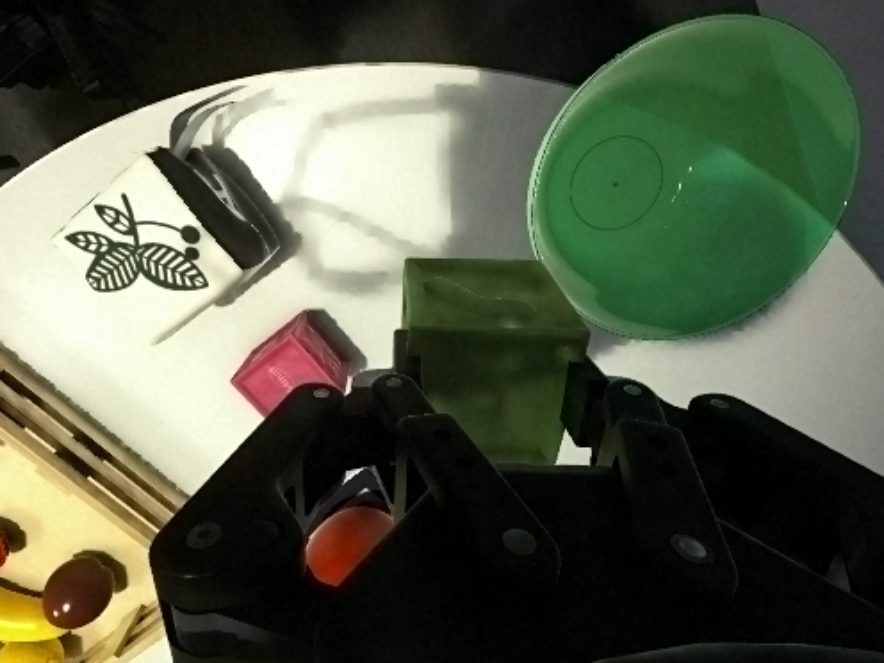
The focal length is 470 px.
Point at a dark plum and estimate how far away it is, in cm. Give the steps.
Position in the image: (81, 599)
Opposite edges: (54, 570), (99, 615)
Size in the image = √((99 − 54)² + (615 − 570)²) = 64 px
Physical size ≈ 5.4 cm
Depth = focal length × physical size ÷ size in the image = 470 × 5.4 ÷ 64 = 39.7 cm
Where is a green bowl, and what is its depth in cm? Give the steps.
Position in the image: (740, 134)
Opposite edges: (611, 60), (785, 290)
Size in the image = √((785 − 611)² + (290 − 60)²) = 288 px
Physical size ≈ 14.9 cm
Depth = focal length × physical size ÷ size in the image = 470 × 14.9 ÷ 288 = 24.3 cm
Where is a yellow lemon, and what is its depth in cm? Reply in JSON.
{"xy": [41, 662], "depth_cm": 42.3}
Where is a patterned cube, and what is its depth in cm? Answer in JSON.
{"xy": [170, 261], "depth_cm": 24.9}
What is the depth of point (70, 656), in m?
0.47
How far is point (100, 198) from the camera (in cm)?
24.0
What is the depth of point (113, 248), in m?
0.25
